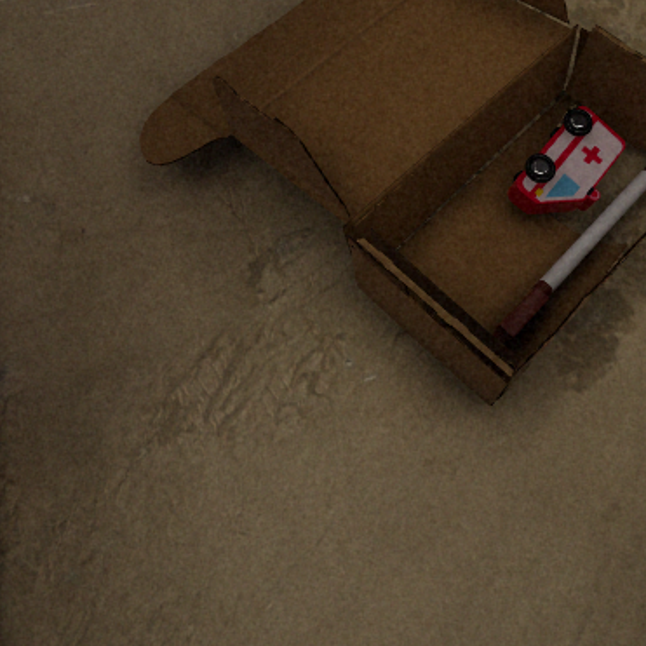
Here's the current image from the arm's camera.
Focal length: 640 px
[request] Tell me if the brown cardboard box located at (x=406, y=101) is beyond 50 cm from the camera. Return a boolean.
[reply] false
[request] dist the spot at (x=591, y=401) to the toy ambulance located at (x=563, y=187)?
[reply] 11.1 cm
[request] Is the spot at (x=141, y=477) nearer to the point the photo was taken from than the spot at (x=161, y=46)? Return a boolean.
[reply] true
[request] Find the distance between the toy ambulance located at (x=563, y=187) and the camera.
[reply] 32.1 cm
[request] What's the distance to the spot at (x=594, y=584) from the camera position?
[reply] 28.1 cm
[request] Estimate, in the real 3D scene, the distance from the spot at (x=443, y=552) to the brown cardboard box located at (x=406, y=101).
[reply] 21.7 cm
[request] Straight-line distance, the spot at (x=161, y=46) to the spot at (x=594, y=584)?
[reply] 37.9 cm
